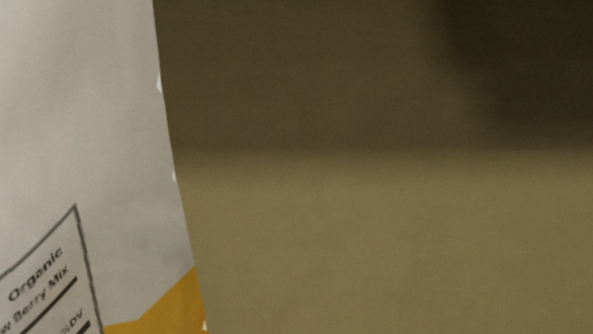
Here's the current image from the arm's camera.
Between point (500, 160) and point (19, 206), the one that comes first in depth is point (19, 206).
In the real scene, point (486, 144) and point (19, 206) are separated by 28.5 centimeters, point to point.
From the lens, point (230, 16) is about 40.0 centimeters away.
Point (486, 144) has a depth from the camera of 34.9 centimeters.
